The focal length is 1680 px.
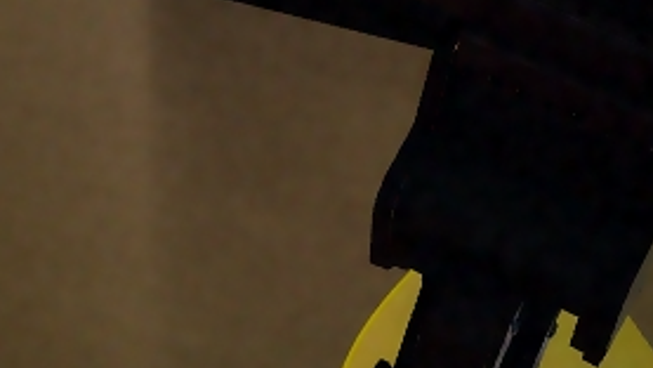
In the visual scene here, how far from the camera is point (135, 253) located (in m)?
0.644

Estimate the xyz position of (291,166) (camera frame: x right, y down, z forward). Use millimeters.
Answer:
(-14, -7, 664)

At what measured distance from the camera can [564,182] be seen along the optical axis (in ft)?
1.126

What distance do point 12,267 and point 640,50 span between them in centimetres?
38.4

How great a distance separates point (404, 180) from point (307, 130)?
0.332 m

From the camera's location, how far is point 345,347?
59.6 centimetres

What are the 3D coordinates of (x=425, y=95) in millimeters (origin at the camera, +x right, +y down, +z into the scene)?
(20, -18, 345)

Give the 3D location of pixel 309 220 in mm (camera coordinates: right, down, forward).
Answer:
(-6, 14, 642)

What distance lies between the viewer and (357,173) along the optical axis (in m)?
0.656

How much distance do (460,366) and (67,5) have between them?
0.442 metres

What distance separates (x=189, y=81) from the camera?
70.9 cm

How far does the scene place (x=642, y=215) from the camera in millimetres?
339

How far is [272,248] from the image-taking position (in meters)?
0.635

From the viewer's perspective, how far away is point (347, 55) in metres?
0.705

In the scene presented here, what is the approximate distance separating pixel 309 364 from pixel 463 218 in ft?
0.847

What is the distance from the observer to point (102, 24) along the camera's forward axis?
0.743 meters
